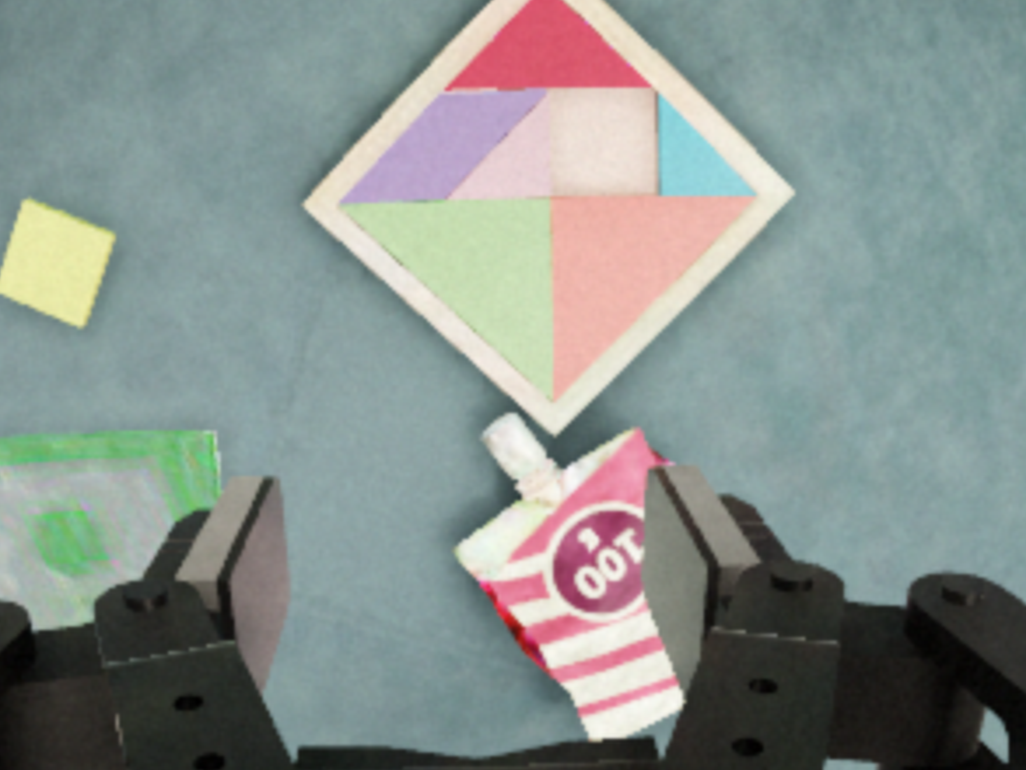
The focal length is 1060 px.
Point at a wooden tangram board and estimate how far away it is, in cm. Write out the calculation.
Pixel: (618, 162)
Edges: (427, 320), (672, 66)
Apparent size = √((672 - 427)² + (320 - 66)²) = 353 px
Real size ≈ 11.8 cm
Distance from the camera = focal length · real size / apparent size = 1060 · 11.8 / 353 = 35.4 cm
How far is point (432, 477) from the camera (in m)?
0.38
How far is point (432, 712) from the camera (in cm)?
41.1
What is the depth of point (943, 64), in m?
0.34
